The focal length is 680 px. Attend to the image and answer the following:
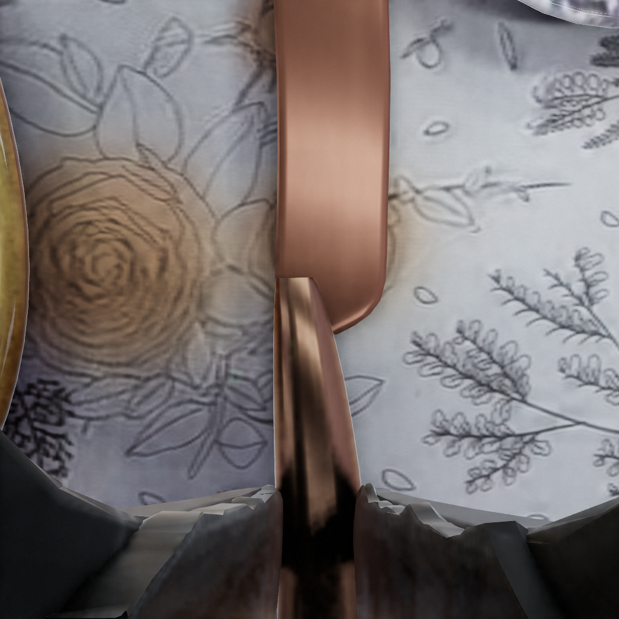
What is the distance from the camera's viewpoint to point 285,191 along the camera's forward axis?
0.104m

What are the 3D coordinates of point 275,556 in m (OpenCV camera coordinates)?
(-0.005, 0.034, 0.093)

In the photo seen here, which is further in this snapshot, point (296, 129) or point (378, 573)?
point (296, 129)

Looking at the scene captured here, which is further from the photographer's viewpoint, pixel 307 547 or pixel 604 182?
pixel 604 182

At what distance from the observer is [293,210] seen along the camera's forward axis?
0.341 ft

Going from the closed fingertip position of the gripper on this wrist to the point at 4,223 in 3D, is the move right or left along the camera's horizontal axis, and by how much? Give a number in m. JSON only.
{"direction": "left", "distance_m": 0.043}

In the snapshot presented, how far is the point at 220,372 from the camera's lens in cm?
12.9

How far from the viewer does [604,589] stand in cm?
2.7

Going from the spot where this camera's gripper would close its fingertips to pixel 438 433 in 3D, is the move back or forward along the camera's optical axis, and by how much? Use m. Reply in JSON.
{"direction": "forward", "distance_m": 0.030}

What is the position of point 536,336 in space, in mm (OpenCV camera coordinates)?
(43, 5, 131)

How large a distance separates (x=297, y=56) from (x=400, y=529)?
0.232 feet

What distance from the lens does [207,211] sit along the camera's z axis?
0.410ft

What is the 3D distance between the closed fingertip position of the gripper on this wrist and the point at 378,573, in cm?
2.9

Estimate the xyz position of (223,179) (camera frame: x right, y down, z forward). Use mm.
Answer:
(-16, -24, 124)

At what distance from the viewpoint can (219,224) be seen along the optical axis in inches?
4.93

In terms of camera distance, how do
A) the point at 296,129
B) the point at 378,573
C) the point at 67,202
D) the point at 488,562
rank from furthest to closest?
the point at 67,202
the point at 296,129
the point at 378,573
the point at 488,562

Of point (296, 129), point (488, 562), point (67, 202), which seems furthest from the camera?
point (67, 202)

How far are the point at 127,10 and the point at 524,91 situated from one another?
0.072m

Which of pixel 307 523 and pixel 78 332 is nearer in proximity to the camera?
pixel 307 523

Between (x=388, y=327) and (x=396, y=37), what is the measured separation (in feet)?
0.172

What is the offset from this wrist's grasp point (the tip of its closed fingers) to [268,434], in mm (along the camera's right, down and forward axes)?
(-9, 1, 28)

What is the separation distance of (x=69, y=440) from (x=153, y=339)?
25mm

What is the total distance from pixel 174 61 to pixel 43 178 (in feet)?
0.103

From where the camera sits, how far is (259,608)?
0.073 m

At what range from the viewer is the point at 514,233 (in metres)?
0.128

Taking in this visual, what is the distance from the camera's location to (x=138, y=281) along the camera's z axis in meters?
0.126

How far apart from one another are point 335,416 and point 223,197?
4.6 cm
